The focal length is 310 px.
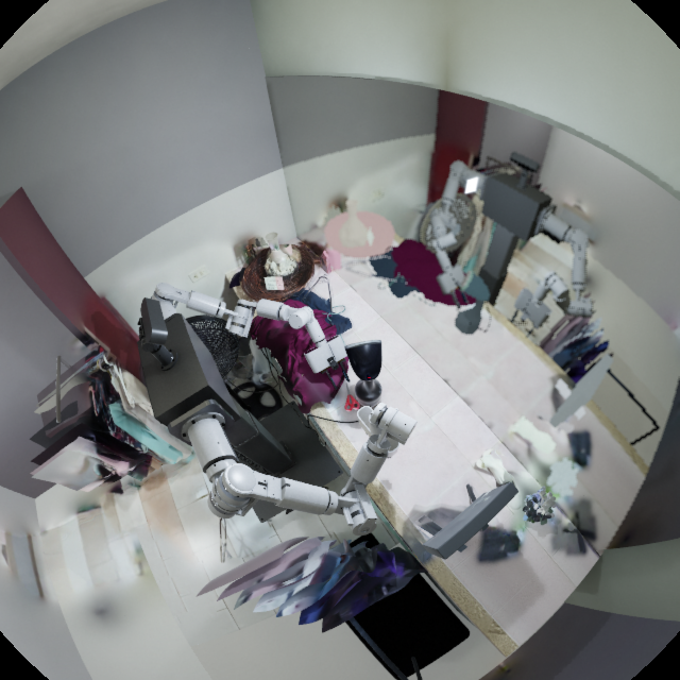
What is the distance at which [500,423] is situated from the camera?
102.4 centimetres

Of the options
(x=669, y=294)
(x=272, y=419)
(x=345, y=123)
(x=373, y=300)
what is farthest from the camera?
(x=272, y=419)

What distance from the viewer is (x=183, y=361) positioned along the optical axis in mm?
768

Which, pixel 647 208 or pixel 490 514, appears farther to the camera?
pixel 490 514

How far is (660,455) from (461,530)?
0.570 meters

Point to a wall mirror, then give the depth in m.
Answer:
(593,292), 0.491 m

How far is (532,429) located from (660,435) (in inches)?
18.56

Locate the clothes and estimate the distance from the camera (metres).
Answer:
(320, 596), 0.833 metres

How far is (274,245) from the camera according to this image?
4.963ft

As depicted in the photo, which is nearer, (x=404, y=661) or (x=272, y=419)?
(x=404, y=661)

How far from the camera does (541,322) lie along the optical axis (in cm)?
66.6

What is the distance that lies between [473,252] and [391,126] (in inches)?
17.10

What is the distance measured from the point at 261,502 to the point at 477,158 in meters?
1.849

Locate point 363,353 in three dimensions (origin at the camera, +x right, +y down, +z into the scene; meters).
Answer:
(0.080, 0.045, 1.031)

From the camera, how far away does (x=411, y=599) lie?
1.151 metres

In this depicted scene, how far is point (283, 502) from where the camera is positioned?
634 millimetres

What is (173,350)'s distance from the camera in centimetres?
78.6

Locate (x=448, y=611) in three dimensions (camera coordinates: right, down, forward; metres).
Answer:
(0.563, 1.403, 1.085)

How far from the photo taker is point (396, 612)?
1.118m

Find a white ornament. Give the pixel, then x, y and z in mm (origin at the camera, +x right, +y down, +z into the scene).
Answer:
(283, 260), at (-301, -420, 1581)
